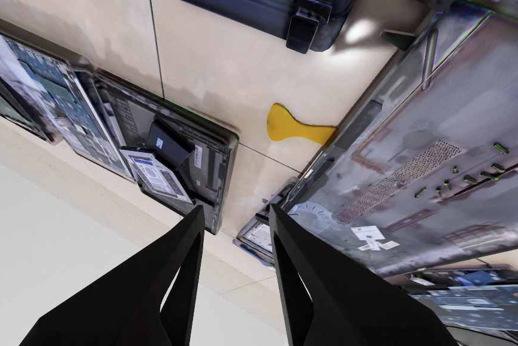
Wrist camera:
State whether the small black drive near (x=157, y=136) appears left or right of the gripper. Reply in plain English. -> To line up with the small black drive near (x=157, y=136), the gripper must shift left.
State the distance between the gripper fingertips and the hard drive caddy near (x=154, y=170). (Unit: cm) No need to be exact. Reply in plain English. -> The distance from the fingertips to the hard drive caddy is 30cm.
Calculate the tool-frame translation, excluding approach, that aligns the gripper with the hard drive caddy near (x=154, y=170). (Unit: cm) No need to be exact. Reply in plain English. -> In the gripper's own frame, pointing the fingers straight at the hard drive caddy near (x=154, y=170) calls for a shift of 15cm to the left and 11cm down.
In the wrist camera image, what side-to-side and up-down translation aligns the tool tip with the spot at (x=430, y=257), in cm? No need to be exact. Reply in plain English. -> Depth aside, aligning with the spot at (x=430, y=257) needs a move of 26cm to the right and 16cm down.
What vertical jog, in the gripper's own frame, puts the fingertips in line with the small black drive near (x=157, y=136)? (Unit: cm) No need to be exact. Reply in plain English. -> The gripper's vertical error to the small black drive near (x=157, y=136), expressed in its own frame, is 3cm down.
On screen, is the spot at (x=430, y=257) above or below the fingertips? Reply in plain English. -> The spot at (x=430, y=257) appears below the fingertips in the picture.
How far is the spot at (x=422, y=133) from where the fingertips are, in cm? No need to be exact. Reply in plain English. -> Measured at the fingertips, my distance to the spot at (x=422, y=133) is 18cm.
